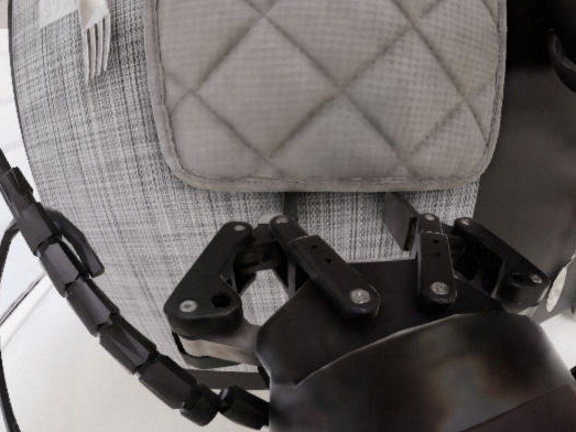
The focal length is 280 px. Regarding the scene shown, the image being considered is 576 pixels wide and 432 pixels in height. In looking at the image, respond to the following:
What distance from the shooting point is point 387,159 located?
0.144m

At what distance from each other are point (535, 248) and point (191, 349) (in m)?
0.296

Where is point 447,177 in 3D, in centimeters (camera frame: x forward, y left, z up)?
(15.3, -9.8, 2.2)

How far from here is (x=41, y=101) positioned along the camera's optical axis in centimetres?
12.9

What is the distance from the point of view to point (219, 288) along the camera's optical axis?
83mm

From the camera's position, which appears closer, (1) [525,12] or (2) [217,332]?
(2) [217,332]

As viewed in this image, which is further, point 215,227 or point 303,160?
point 215,227

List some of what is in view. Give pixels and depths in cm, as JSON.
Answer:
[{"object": "silver spoon", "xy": [553, 295], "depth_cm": 22.6}]

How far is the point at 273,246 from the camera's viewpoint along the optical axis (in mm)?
121

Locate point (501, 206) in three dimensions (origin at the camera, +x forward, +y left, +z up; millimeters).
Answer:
(176, -167, 5)

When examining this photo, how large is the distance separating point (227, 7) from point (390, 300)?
13.9cm

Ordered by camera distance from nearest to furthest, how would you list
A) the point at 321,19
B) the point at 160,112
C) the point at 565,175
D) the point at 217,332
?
the point at 217,332 < the point at 321,19 < the point at 160,112 < the point at 565,175

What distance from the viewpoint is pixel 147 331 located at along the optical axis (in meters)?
0.224

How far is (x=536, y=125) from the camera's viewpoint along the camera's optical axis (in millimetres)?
145

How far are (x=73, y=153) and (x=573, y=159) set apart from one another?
40.4cm

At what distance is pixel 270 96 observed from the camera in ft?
0.410

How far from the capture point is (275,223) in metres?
0.120

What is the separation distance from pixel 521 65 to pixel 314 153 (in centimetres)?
16.5
